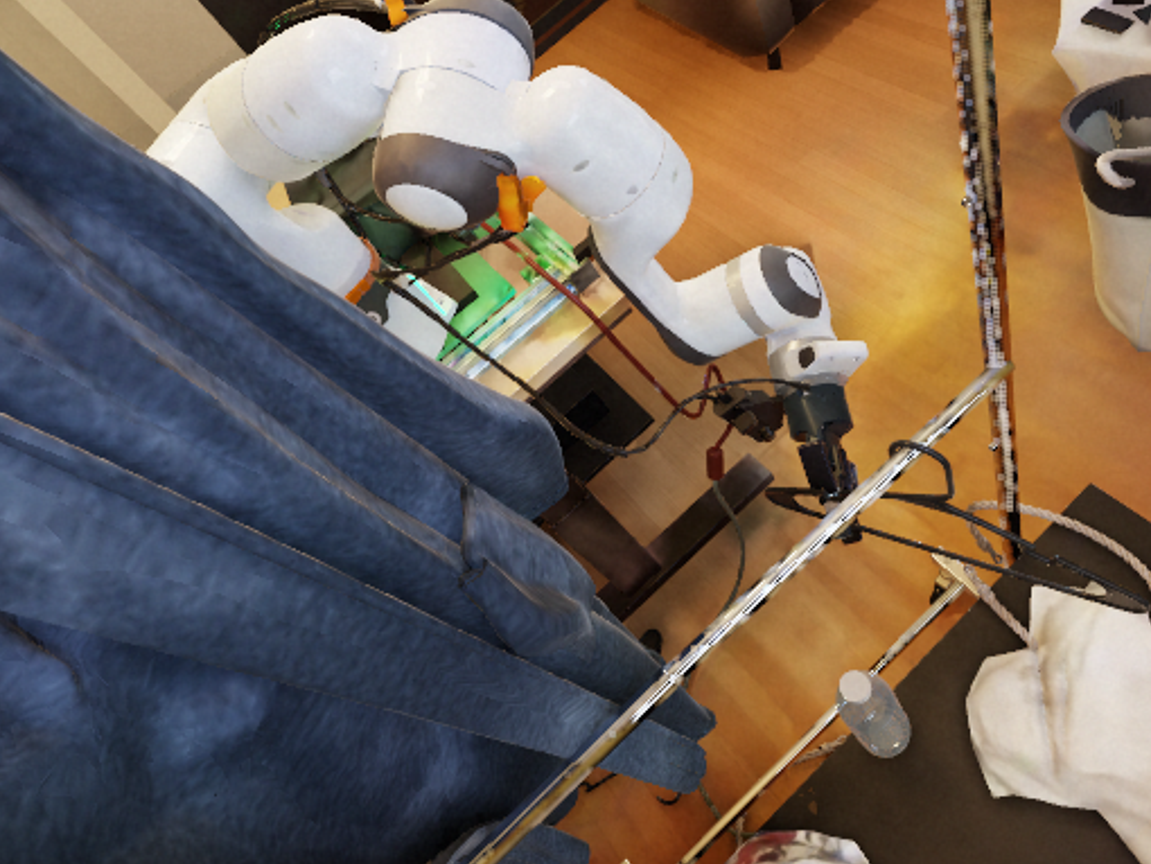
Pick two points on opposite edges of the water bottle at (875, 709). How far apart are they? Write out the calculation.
Actual size ≈ 5.9 cm
Endpoints: (850, 730), (895, 694)
Size in the image = √((895 - 850)² + (730 - 694)²) = 58 px
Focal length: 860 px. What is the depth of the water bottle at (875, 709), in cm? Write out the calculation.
Depth = focal length · actual size / size in the image = 860 · 5.9 / 58 = 87.5 cm
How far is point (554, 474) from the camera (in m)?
0.718
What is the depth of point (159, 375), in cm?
38.3
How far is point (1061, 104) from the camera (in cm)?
205.6
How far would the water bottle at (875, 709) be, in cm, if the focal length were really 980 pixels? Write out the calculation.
Depth = focal length · actual size / size in the image = 980 · 5.9 / 58 = 99.7 cm
